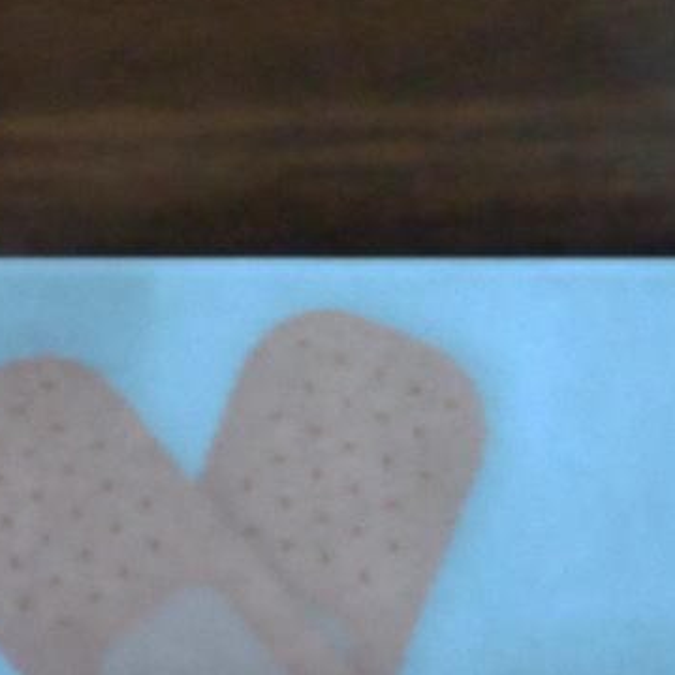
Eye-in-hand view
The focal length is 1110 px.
Q: Distance of the surface at (331,29) from the lens (mm)?
A: 102 millimetres.
Q: camera to the surface at (307,672) distance pls
[mm]
A: 63 millimetres.
Q: What's nearer the camera in this picture, the surface at (324,64) or the surface at (104,403)?
A: The surface at (104,403).
Q: Need to know the nearer one: the surface at (279,361) or the surface at (4,213).
A: The surface at (279,361).
Q: How far apart are the surface at (331,29) and the surface at (324,64) in real space, point to point (mm)?
A: 3 millimetres.
Q: How far is the surface at (281,311) located from the surface at (104,403) (mm)?
A: 11 millimetres.
